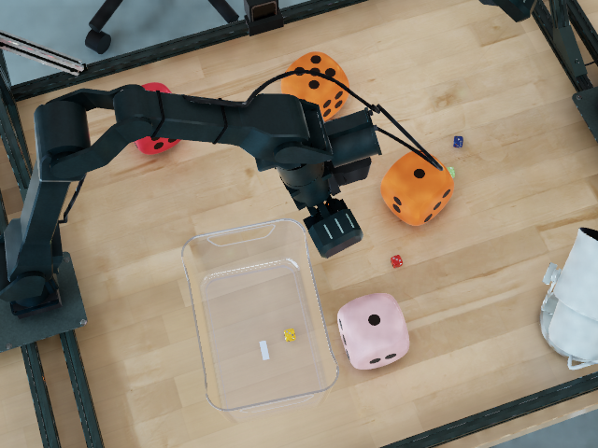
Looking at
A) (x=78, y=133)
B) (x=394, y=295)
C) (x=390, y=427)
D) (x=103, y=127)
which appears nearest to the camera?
(x=78, y=133)

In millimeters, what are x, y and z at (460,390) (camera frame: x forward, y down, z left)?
(1368, 227, -219)

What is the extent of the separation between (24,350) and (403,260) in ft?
1.803

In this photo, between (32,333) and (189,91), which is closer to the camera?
(32,333)

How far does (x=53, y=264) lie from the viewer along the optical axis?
1278 millimetres

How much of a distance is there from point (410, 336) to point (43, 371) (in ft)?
1.684

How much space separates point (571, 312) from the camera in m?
1.296

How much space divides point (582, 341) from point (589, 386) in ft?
0.294

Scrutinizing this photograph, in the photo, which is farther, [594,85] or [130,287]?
[594,85]

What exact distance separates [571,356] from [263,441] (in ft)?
1.385

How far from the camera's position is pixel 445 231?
148.3 centimetres

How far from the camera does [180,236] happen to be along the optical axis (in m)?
1.488

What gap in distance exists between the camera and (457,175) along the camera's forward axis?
1.527 metres

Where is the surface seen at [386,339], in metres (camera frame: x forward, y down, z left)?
(1.320, 0.151, -0.115)

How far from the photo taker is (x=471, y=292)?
4.710 feet

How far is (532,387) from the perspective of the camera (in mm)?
1368

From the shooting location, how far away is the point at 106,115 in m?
1.593
